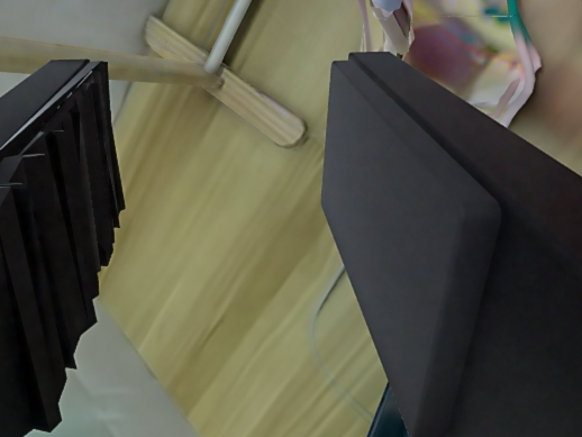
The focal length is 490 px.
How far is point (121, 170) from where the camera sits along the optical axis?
0.551m

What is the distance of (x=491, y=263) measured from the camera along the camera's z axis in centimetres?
4.2

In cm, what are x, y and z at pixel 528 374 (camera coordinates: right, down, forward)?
(1.6, 1.0, 3.9)

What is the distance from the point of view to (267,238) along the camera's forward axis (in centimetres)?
46.7

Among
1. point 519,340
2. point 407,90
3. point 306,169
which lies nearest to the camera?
point 519,340

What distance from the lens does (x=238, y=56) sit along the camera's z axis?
449 mm

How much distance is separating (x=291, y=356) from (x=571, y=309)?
45.6 centimetres

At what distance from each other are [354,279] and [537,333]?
35 millimetres

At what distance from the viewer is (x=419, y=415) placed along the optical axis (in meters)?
0.052

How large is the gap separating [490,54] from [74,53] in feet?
0.924

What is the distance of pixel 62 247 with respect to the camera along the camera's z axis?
0.053 m

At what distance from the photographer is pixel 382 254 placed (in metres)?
0.059

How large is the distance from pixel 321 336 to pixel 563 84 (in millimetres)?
267

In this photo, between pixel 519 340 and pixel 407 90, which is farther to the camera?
pixel 407 90

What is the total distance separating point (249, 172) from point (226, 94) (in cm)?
7.8

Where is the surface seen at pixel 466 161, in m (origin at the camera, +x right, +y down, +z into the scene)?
(0.015, -0.005, 0.045)

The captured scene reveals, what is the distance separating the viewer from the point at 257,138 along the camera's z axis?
0.454 meters

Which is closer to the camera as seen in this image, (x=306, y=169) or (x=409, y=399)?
(x=409, y=399)

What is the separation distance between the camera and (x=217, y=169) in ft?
1.583

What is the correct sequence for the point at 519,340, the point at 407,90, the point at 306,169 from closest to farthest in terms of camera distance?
the point at 519,340
the point at 407,90
the point at 306,169

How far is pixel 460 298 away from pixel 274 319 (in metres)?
0.443

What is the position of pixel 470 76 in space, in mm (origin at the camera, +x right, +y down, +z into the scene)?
(120, -100, 350)
